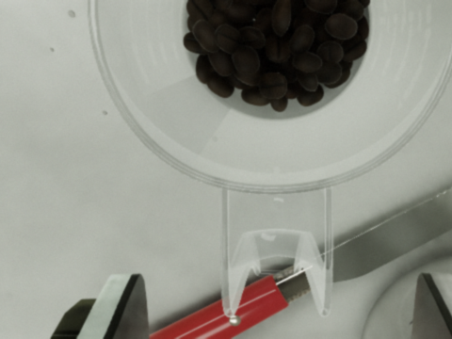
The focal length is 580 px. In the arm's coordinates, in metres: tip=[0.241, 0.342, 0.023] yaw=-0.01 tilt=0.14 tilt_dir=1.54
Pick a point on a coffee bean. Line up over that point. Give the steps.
Coffee bean: at (273, 85)
Spot straight below the gripper: (279, 230)
Error right in the picture ≈ -0.001 m
Error up in the picture ≈ 0.044 m
Picture right, in the arm's axes = (cos(yaw), sin(yaw)) = (cos(-0.01), sin(-0.01)) = (1.000, -0.010)
Picture up, in the arm's axes = (-sin(yaw), cos(yaw)) = (0.010, 1.000)
Move = error right · picture right + error up · picture up = -0.001 · (1.000, -0.010) + 0.044 · (0.010, 1.000) = (-0.001, 0.044) m
Target = tip + move = (0.241, 0.342) + (-0.001, 0.044) = (0.240, 0.386) m
Length of the move = √((-0.001)² + 0.044²) = 0.044 m
Lined up already (within 0.02 m)? 0.044 ≥ 0.02, so no
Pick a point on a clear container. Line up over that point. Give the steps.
Clear container: at (263, 216)
Spot straight below the gripper: (279, 230)
Error right in the picture ≈ -0.004 m
Error up in the picture ≈ 0.015 m
Picture right, in the arm's axes = (cos(yaw), sin(yaw)) = (cos(-0.01), sin(-0.01)) = (1.000, -0.010)
Picture up, in the arm's axes = (-sin(yaw), cos(yaw)) = (0.010, 1.000)
Move = error right · picture right + error up · picture up = -0.004 · (1.000, -0.010) + 0.015 · (0.010, 1.000) = (-0.004, 0.015) m
Target = tip + move = (0.241, 0.342) + (-0.004, 0.015) = (0.237, 0.357) m
Length of the move = √((-0.004)² + 0.015²) = 0.016 m
Lined up already (within 0.02 m)? 0.016 < 0.02, so yes
